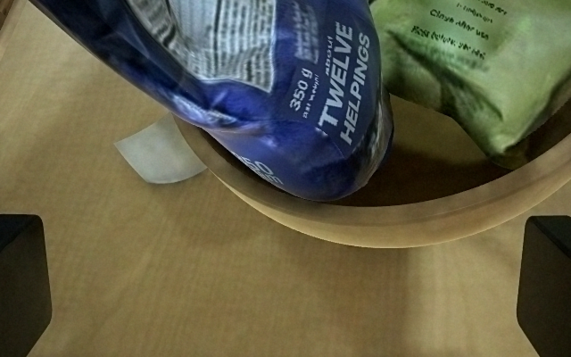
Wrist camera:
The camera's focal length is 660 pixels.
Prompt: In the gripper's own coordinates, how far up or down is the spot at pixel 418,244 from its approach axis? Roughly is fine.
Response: 8cm down

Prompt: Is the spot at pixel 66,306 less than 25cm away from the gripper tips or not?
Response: nope

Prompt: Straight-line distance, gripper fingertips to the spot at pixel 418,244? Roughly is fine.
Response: 22cm

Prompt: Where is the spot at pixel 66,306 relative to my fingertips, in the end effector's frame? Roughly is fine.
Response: 16cm to the left, 18cm down, 32cm forward

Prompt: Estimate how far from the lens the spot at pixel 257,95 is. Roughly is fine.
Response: 26cm

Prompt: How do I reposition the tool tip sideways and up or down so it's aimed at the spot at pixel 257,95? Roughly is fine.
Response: 1cm to the left, 1cm up

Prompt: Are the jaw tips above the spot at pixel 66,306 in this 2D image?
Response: yep

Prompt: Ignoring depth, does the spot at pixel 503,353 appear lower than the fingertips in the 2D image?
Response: yep

